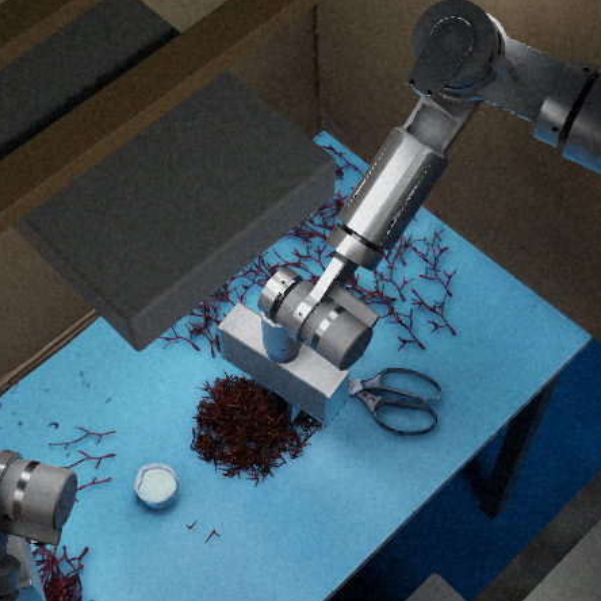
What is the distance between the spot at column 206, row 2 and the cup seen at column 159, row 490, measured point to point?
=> ~62 cm
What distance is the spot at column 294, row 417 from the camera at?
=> ~155 cm
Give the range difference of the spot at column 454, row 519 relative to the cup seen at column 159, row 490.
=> ~78 cm
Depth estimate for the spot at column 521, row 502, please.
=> ~231 cm
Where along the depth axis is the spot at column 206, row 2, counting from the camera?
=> ~143 cm
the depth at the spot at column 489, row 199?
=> ~161 cm
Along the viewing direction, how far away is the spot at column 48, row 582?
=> ~147 cm
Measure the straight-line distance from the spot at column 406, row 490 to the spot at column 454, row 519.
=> ~79 cm
